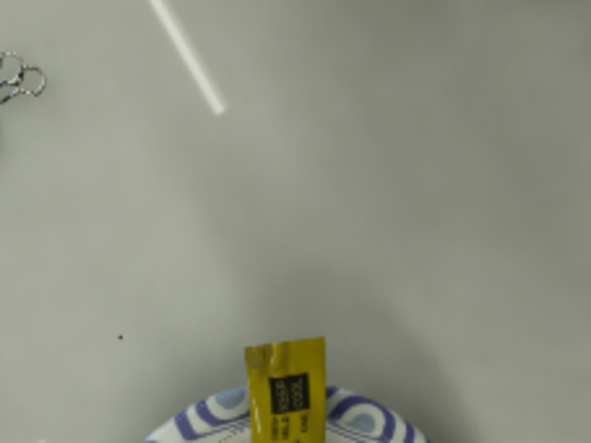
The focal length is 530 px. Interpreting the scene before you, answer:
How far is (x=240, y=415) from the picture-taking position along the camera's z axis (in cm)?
19.4

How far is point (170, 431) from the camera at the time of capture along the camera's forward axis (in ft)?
0.63

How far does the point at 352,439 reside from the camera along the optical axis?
215mm

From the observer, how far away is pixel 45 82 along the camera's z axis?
0.755 ft

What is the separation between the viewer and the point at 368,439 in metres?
0.20

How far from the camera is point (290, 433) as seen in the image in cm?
18.2

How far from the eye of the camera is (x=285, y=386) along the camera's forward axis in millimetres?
184
